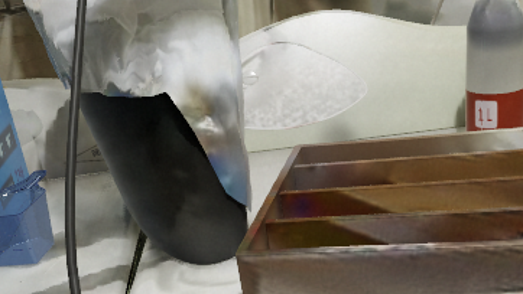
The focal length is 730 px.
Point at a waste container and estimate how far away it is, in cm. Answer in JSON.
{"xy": [163, 121], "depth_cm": 66.9}
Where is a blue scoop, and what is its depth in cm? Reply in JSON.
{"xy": [28, 231], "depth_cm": 75.6}
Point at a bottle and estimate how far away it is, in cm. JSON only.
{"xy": [493, 39], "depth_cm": 84.0}
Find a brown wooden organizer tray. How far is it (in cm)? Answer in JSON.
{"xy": [295, 257], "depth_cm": 60.2}
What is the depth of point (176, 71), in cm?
64.4
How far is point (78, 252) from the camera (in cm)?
79.5
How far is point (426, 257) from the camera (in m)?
0.584
